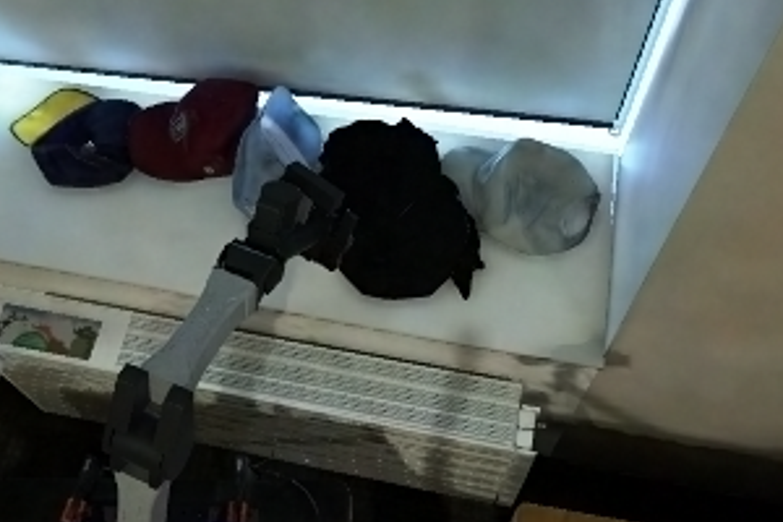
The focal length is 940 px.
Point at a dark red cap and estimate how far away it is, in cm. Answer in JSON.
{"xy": [194, 139], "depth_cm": 166.5}
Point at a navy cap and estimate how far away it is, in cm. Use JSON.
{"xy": [79, 137], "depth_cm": 176.4}
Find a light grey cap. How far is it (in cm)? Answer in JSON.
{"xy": [518, 215], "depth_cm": 158.1}
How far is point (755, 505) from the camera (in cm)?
204.7
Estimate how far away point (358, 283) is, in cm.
157.5
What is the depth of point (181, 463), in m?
1.13
